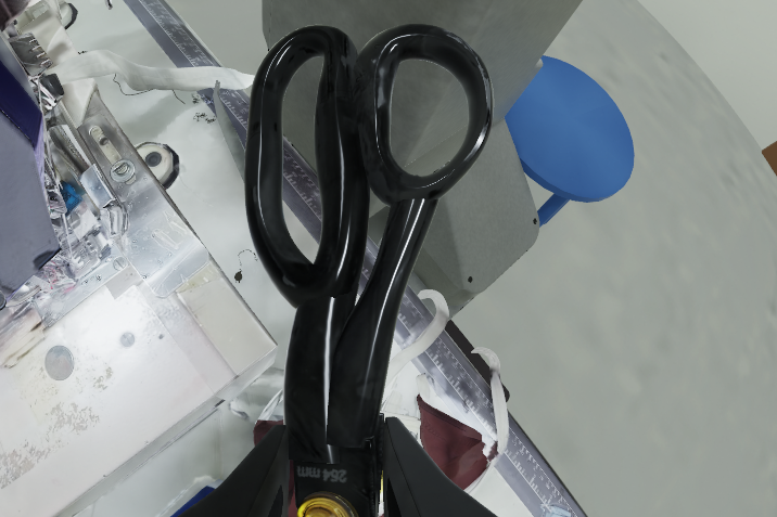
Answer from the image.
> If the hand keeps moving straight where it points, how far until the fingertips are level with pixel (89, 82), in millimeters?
Close to 185 mm.
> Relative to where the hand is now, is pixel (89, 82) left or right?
Left.
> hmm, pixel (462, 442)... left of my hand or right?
Pretty sure it's right.
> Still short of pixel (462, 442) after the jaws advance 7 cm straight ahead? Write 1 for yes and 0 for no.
1
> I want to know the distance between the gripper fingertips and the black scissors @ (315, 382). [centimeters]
The gap is 1.6 cm.
